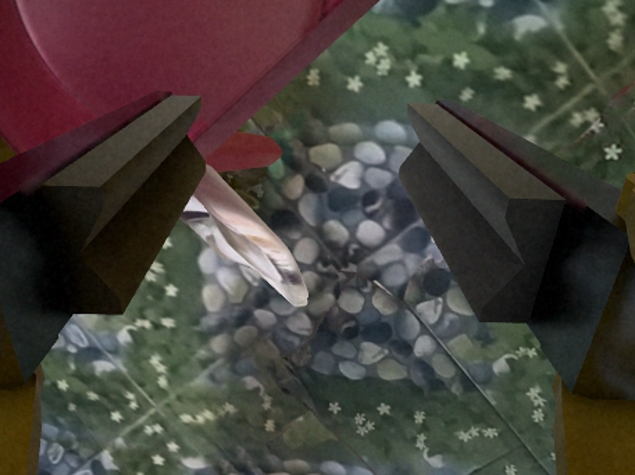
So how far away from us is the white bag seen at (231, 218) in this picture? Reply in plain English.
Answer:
About 0.333 m from the camera.
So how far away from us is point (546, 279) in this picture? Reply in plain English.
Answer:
About 0.066 m from the camera.
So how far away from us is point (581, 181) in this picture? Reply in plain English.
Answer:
About 0.067 m from the camera.
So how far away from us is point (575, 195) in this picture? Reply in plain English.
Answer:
About 0.061 m from the camera.
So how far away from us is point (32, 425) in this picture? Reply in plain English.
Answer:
About 0.052 m from the camera.
